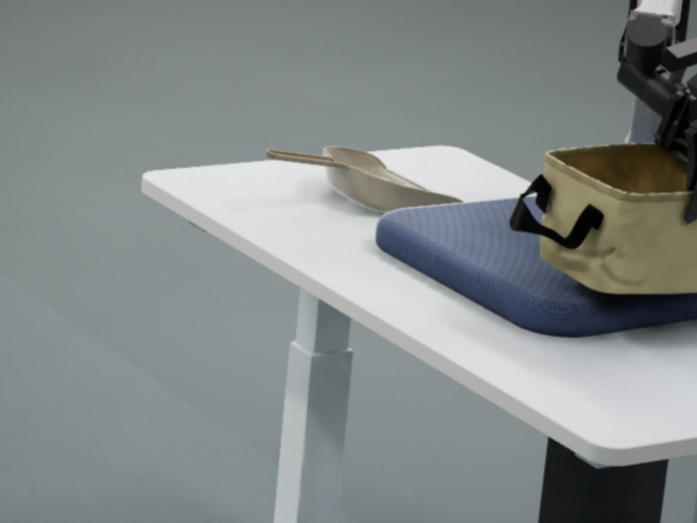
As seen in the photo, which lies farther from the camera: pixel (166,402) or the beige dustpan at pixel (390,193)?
Pixel (166,402).

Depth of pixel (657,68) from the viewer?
4.34 metres.

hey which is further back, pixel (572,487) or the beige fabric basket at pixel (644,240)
Pixel (572,487).

